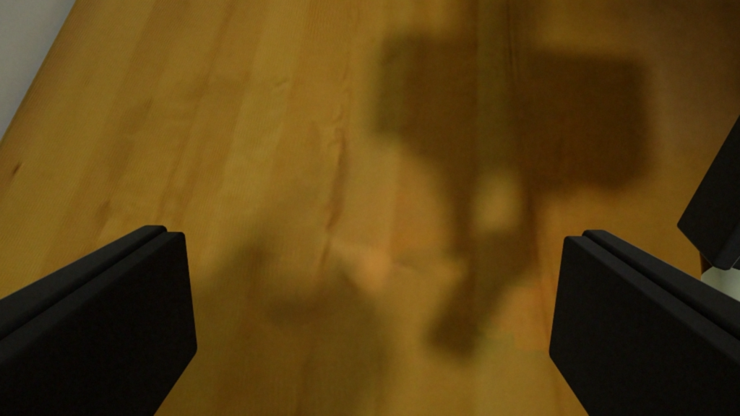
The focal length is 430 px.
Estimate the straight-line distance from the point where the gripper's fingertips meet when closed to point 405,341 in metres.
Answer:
0.19

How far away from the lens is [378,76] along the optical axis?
13.30 inches

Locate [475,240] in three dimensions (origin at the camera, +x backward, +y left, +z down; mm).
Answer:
(-261, -65, 20)

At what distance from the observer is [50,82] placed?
1.519ft

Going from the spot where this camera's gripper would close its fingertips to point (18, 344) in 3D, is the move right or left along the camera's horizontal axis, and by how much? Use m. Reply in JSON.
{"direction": "left", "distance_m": 0.032}

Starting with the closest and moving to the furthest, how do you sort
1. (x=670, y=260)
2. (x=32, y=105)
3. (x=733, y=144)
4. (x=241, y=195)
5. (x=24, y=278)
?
(x=733, y=144) < (x=670, y=260) < (x=241, y=195) < (x=24, y=278) < (x=32, y=105)

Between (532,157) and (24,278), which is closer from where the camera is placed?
(532,157)

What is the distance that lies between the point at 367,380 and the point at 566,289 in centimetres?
19.8

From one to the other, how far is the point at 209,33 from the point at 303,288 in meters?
0.29

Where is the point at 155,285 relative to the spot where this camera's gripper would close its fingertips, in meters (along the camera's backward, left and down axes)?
(0.012, 0.031, -0.004)

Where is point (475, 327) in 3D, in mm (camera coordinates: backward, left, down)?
(-240, -59, 67)

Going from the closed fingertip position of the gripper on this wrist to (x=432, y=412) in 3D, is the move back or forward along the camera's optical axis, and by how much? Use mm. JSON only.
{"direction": "forward", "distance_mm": 156}

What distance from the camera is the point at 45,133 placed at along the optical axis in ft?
1.40

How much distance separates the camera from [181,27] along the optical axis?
43.9cm

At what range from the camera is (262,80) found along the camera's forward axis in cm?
37.3

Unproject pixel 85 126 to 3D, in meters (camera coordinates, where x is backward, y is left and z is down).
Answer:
(-0.414, 0.275, -0.079)

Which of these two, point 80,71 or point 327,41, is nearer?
point 327,41

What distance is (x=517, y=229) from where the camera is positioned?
25.7 centimetres

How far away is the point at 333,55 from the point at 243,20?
0.391ft

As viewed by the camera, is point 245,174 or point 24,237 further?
point 24,237

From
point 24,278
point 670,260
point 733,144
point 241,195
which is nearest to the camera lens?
point 733,144

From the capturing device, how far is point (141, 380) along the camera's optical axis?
0.186 feet

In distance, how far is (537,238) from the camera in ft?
0.82

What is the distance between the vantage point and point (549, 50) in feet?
1.00

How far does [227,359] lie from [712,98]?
0.34 meters

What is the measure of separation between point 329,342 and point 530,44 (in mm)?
251

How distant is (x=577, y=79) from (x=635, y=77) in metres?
0.03
